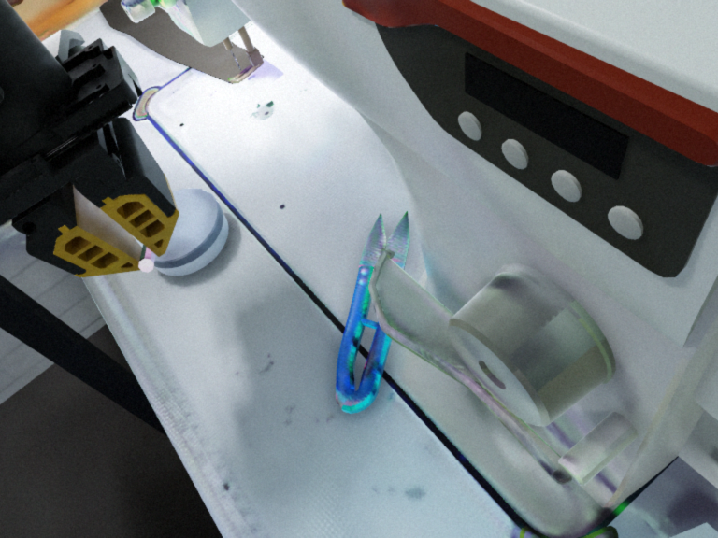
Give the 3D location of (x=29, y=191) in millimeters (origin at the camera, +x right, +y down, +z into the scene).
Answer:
(-135, -32, 236)

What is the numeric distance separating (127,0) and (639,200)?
375 mm

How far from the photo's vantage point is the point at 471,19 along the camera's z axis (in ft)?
0.53

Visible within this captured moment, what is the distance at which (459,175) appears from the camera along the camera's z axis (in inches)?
8.59

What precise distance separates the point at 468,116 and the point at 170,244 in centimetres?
28.5

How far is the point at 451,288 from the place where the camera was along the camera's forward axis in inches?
11.76

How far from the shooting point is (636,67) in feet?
0.43

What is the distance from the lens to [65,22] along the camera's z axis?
68.2 cm

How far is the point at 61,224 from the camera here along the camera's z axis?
0.26m

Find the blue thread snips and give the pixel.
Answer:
[349, 350]

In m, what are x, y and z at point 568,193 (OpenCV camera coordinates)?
(0.058, -0.021, 0.170)

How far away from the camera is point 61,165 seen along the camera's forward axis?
0.804ft

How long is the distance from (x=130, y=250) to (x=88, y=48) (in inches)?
3.92

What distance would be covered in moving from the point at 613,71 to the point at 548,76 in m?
0.02

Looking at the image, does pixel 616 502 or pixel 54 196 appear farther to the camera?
pixel 616 502

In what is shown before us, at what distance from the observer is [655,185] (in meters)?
0.14

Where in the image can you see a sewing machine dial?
(533, 379)

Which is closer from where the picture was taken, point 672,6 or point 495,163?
point 672,6

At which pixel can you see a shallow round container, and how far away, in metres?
[201, 260], 0.419 metres

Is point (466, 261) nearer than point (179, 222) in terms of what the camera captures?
Yes

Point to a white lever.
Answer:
(418, 308)
